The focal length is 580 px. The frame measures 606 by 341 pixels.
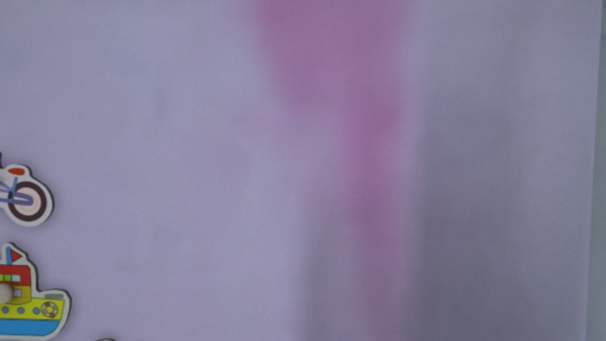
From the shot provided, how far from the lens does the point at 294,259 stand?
0.36 meters

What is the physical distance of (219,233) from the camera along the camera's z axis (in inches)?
14.23

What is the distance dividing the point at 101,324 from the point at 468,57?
0.930 feet

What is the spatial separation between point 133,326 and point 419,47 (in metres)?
0.25

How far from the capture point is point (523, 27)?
33.9 cm

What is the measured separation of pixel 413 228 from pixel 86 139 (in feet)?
0.69

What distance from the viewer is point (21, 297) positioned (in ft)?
1.21

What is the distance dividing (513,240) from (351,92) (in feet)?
0.44

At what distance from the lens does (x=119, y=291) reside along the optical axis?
36.9 centimetres

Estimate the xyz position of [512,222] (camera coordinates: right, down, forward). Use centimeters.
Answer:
(12.7, 3.1, 34.9)

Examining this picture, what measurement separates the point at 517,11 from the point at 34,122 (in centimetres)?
30.2

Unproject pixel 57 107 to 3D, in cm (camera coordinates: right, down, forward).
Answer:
(-15.4, -3.9, 36.1)

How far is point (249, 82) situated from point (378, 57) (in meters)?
0.08

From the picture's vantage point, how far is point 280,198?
357mm

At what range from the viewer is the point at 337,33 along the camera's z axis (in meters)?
0.35

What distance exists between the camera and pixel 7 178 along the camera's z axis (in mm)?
363

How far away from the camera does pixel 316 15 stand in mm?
346

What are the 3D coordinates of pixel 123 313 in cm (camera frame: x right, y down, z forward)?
(-11.5, 9.1, 37.0)
